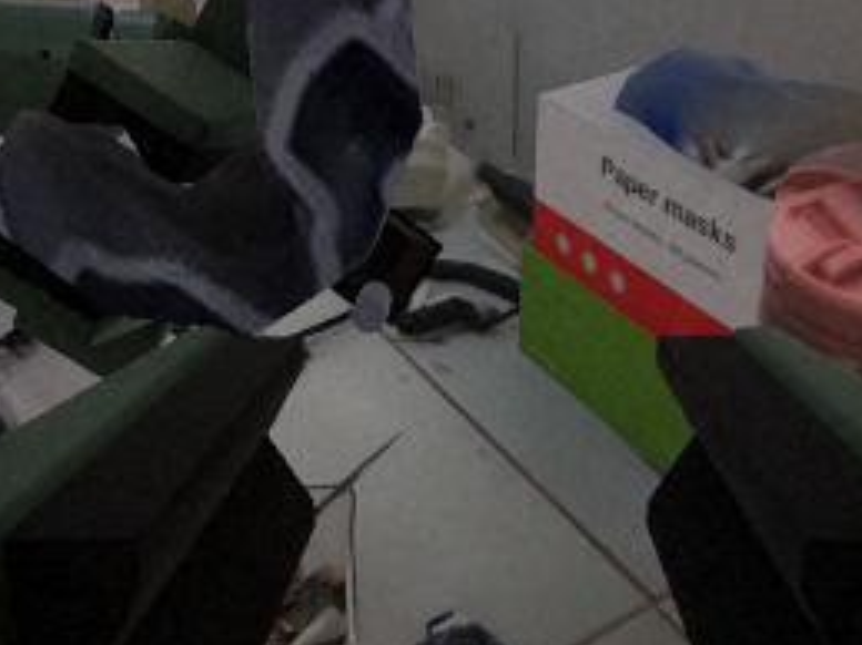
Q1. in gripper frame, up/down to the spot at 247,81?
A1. Move 1.5 inches up.

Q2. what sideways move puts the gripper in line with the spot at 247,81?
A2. I'd say 1.9 inches to the left.

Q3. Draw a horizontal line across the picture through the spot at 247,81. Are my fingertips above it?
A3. No.

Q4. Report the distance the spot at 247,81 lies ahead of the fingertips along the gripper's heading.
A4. 4.2 inches.

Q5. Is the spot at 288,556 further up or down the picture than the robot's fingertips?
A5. In the picture, the spot at 288,556 appears further down.

